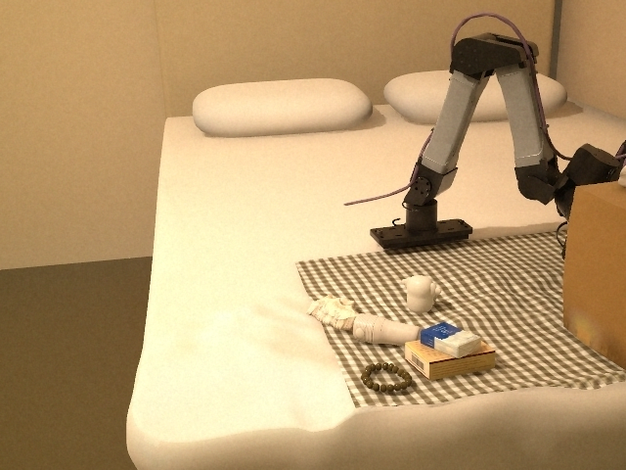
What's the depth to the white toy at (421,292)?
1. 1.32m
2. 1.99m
1
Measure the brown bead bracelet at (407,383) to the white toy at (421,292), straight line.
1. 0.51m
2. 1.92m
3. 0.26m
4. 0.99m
3
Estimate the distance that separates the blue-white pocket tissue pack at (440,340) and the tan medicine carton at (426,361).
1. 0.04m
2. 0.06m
1
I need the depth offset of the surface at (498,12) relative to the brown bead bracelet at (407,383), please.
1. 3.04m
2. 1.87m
2
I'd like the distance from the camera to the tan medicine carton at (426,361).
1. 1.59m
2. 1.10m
2
